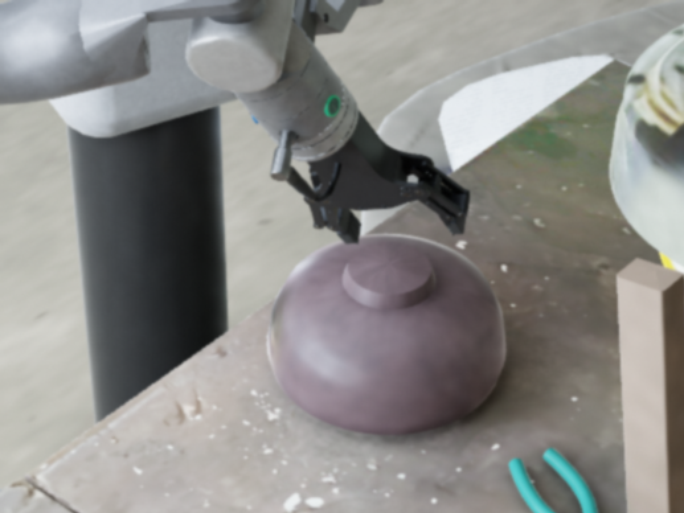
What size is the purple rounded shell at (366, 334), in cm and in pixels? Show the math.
True size ~ 18.1 cm
Edge pixels: (268, 334), (504, 334)
Apparent size = 504 - 268 = 236 px
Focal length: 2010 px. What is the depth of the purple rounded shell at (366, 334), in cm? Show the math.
Distance from the camera = focal length * true size / apparent size = 2010 * 18.1 / 236 = 154.2 cm
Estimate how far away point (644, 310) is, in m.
1.036
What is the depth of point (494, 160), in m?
1.815
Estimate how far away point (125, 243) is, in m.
1.707
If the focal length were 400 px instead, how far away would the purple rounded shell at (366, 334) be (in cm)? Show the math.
Distance from the camera = focal length * true size / apparent size = 400 * 18.1 / 236 = 30.7 cm
